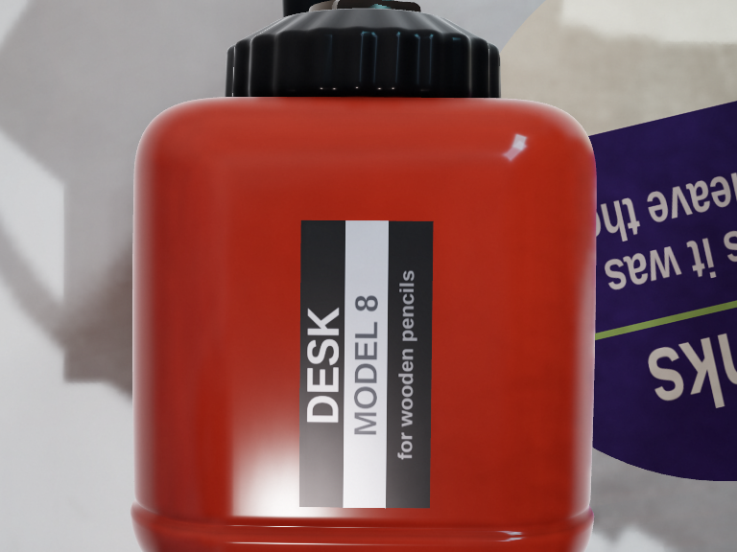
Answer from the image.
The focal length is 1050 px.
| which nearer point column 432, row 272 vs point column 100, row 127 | Point column 432, row 272. |
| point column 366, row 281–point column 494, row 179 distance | 2.0 centimetres. |
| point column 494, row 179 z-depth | 12.8 centimetres. |
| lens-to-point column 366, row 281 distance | 12.7 centimetres. |
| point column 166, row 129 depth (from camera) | 13.1 centimetres. |
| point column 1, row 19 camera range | 23.8 centimetres. |
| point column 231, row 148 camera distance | 12.7 centimetres. |
